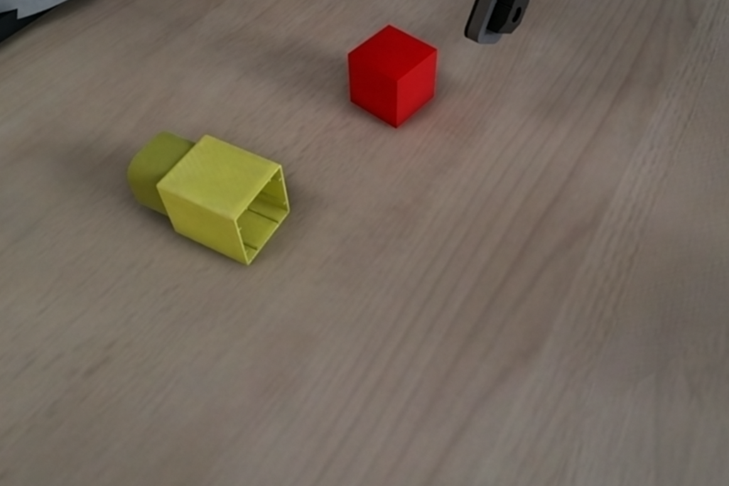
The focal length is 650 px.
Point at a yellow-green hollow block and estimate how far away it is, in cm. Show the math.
Position in the image: (219, 200)
Edges: (136, 154), (280, 222)
Size in the image = √((280 - 136)² + (222 - 154)²) = 159 px
True size ≈ 6.3 cm
Depth = focal length × true size / size in the image = 650 × 6.3 / 159 = 25.8 cm
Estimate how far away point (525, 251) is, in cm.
26.4
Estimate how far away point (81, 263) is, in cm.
25.9
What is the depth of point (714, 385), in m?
0.227
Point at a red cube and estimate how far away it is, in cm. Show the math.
Position in the image: (382, 71)
Edges: (368, 112), (413, 37)
Size in the image = √((413 - 368)² + (112 - 37)²) = 87 px
True size ≈ 4.2 cm
Depth = focal length × true size / size in the image = 650 × 4.2 / 87 = 31.4 cm
